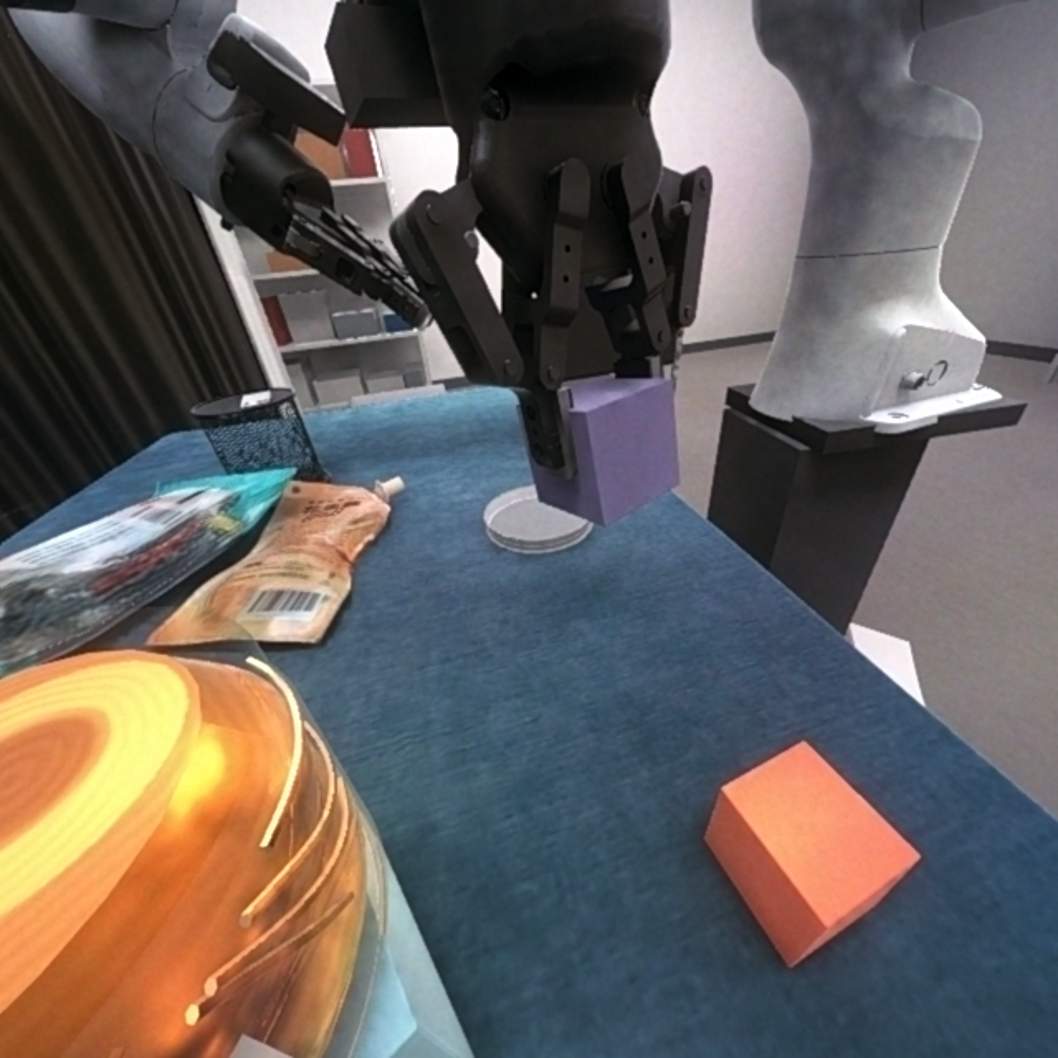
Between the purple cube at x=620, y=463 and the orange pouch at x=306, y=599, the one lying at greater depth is the orange pouch.
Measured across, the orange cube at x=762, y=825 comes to 4.8 centimeters.
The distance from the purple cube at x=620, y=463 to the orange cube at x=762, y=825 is 12.8 centimeters.
